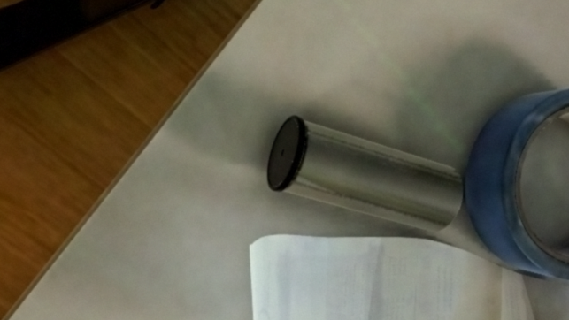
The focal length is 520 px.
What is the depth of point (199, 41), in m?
0.953
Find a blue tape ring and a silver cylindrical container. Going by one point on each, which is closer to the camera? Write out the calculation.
Blue tape ring: at (495, 189), depth ≈ 24.7 cm
Silver cylindrical container: at (360, 186), depth ≈ 21.7 cm
Compare the depths: 21.7 < 24.7
Closer to the camera: silver cylindrical container
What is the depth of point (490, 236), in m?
0.260
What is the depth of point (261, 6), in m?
0.238
